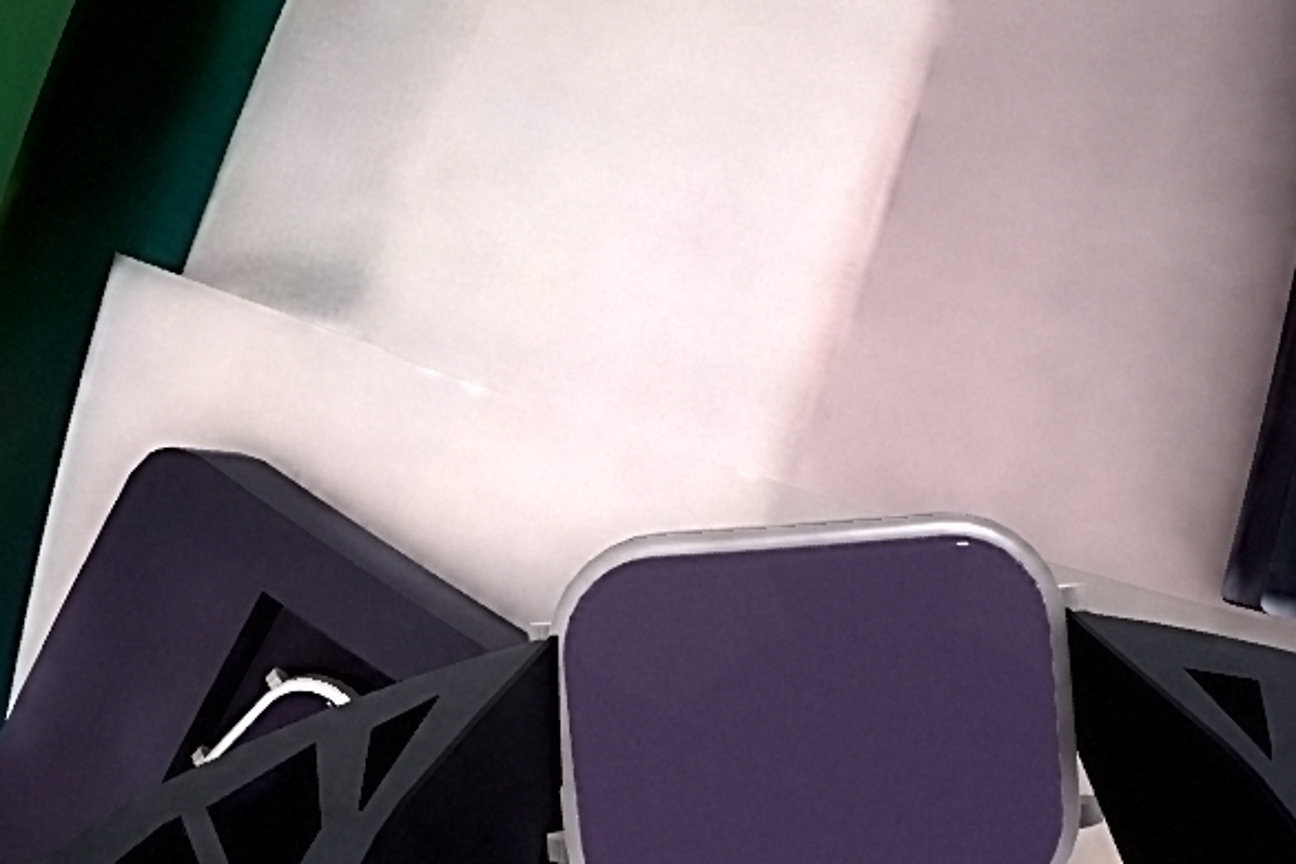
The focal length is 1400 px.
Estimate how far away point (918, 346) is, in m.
0.23
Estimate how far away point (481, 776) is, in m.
0.09
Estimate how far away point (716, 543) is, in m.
0.12
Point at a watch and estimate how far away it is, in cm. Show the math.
Position in the image: (701, 712)
Edge pixels: (563, 761), (1074, 723)
Apparent size = sqrt((1074 - 563)^2 + (761 - 723)^2) = 512 px
Actual size ≈ 4.3 cm
Depth = focal length * actual size / apparent size = 1400 * 4.3 / 512 = 11.8 cm
